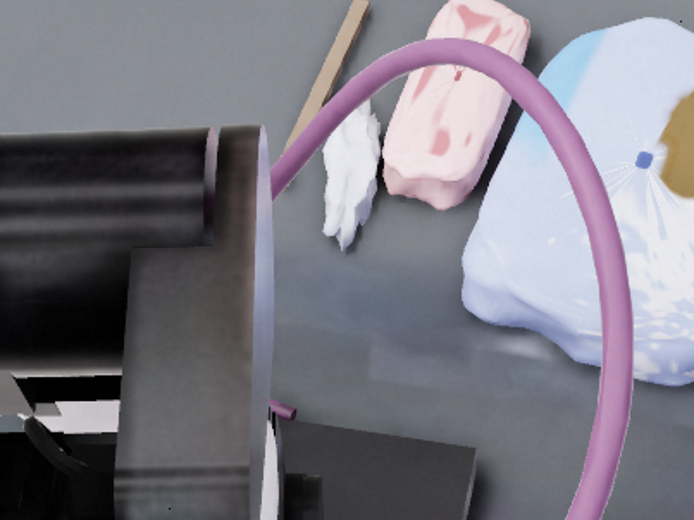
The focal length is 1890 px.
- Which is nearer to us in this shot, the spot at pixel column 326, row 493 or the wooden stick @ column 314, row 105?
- The spot at pixel column 326, row 493
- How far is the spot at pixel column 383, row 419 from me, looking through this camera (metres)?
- 0.903 metres
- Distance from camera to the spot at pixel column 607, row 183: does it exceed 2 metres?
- No
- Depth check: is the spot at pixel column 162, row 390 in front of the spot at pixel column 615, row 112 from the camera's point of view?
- Yes
